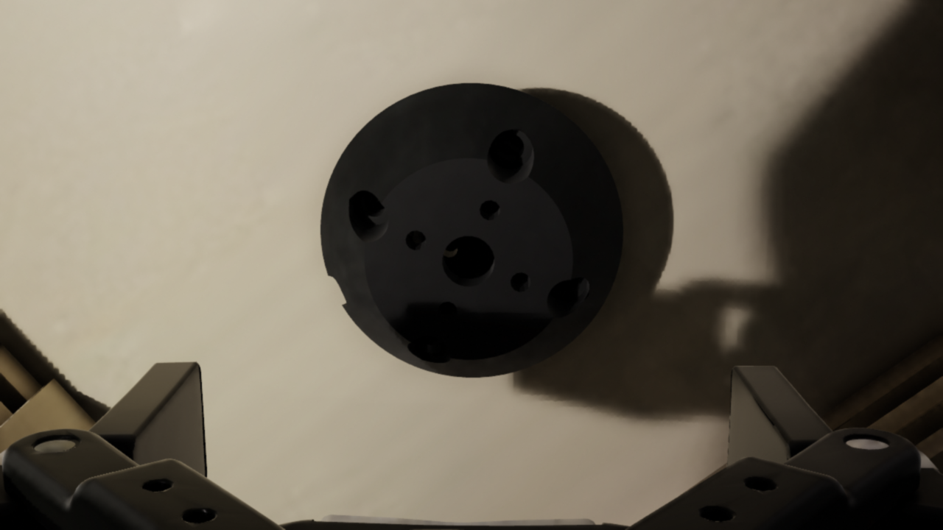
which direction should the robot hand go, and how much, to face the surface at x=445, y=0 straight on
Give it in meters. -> left 0.006 and up 0.070
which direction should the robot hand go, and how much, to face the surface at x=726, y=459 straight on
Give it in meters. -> right 0.076 and down 0.062
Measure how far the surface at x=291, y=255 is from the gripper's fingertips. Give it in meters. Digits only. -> 0.136
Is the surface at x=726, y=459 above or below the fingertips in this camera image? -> below
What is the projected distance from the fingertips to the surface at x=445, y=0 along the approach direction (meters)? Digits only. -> 0.122
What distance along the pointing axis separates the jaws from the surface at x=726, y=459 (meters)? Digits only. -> 0.126
